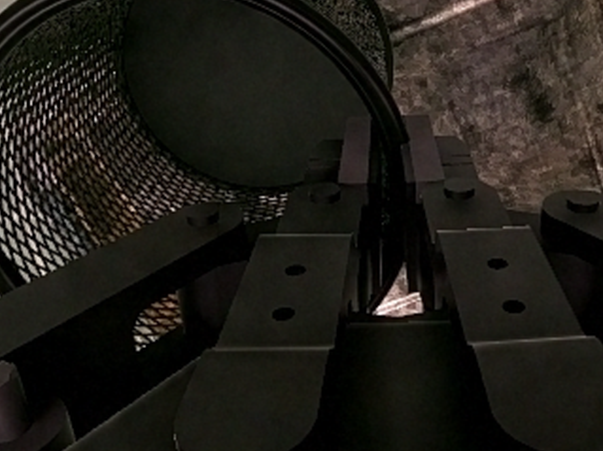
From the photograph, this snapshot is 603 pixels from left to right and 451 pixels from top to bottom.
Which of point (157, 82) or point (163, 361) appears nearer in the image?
point (163, 361)

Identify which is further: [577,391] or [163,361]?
[163,361]

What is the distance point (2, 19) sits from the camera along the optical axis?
5.26 inches

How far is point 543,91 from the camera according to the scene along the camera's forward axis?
26.9 cm

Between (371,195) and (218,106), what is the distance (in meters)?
0.12

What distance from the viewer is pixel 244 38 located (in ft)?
0.73

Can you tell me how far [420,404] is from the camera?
0.07 m

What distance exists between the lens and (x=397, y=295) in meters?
0.32

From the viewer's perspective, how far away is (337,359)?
0.08 metres

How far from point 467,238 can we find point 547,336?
2.2cm

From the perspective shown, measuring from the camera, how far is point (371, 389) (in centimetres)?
7.8

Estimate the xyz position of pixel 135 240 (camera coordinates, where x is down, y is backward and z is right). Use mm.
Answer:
(2, -110, -23)

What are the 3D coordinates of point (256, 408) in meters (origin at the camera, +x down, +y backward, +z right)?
(0.015, -0.064, -0.004)

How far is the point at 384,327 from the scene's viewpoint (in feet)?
0.29

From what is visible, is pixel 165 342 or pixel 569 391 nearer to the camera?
pixel 569 391

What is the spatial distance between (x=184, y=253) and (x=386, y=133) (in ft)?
0.16
